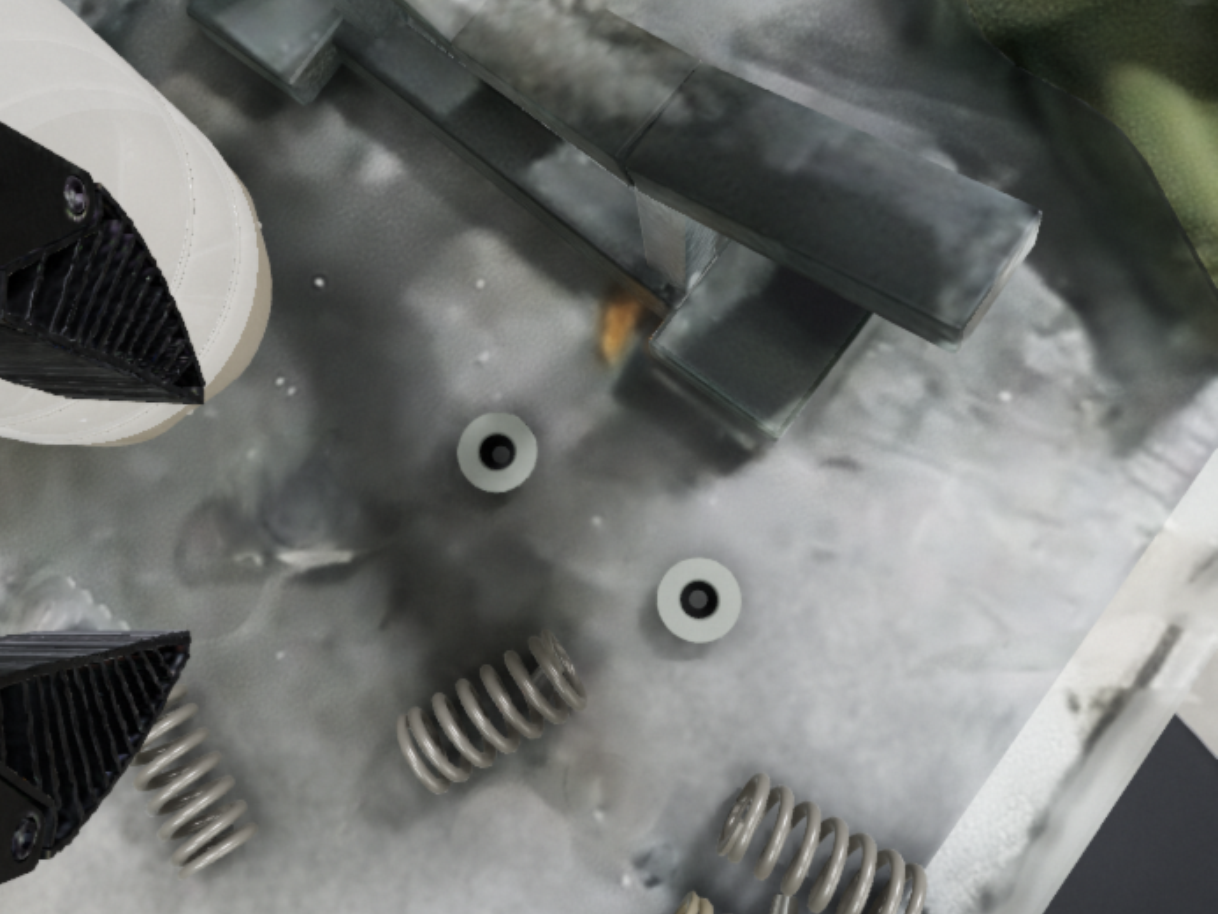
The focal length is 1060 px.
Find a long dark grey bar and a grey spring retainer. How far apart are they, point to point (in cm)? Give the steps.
Long dark grey bar: pixel (746, 166), depth ≈ 21.1 cm
Grey spring retainer: pixel (670, 602), depth ≈ 31.6 cm
Offset in the image plane ≈ 10.4 cm
Depth offset = 31.6 − 21.1 = 10.5 cm
Distance = √(offset in the image plane² + depth offset²) = √(10.4² + 10.5²) = 14.8 cm
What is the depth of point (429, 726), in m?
0.323
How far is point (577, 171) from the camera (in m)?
0.329
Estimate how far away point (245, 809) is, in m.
0.320
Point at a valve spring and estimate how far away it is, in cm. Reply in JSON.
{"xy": [449, 772], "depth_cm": 30.3}
